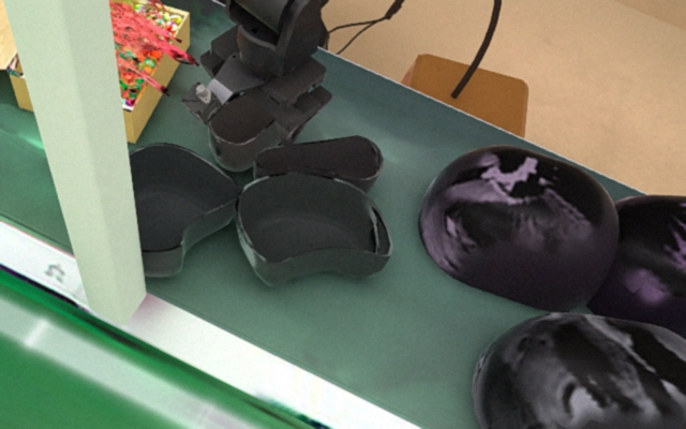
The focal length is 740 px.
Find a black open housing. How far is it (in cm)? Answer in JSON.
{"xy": [341, 234], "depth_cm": 79.3}
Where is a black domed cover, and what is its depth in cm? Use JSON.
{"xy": [511, 249], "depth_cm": 73.7}
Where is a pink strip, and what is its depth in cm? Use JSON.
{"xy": [155, 28], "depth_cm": 82.1}
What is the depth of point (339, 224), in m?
0.795
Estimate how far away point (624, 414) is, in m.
0.626
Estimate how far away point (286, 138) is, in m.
0.764
